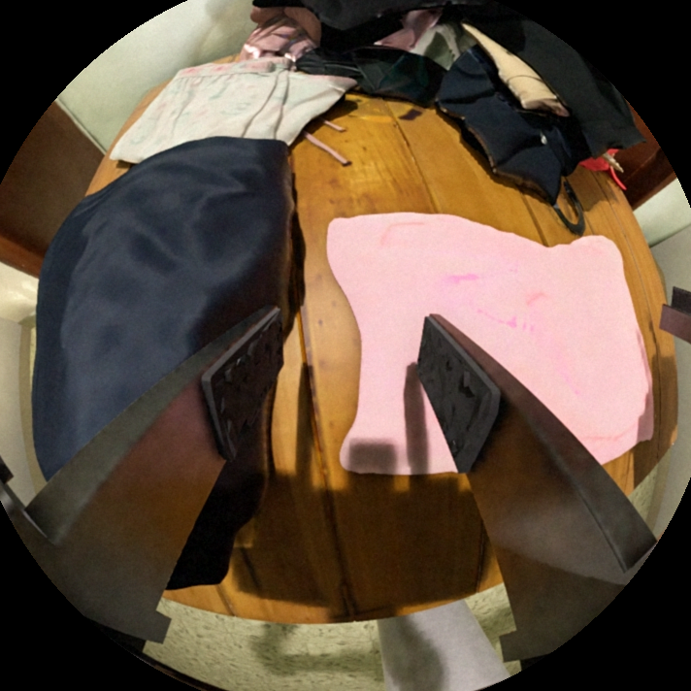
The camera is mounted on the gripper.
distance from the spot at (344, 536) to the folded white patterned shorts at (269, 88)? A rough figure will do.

0.37 m.

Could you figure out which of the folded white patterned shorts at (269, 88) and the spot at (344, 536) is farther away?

The folded white patterned shorts at (269, 88).

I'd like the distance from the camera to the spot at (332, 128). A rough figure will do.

0.17 m.

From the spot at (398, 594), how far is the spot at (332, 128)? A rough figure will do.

0.38 m.

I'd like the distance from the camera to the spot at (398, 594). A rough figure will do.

0.12 m.

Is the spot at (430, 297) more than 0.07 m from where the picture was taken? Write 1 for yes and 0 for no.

1

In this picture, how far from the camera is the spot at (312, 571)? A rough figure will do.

0.12 m.

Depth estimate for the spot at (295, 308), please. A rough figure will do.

0.15 m.

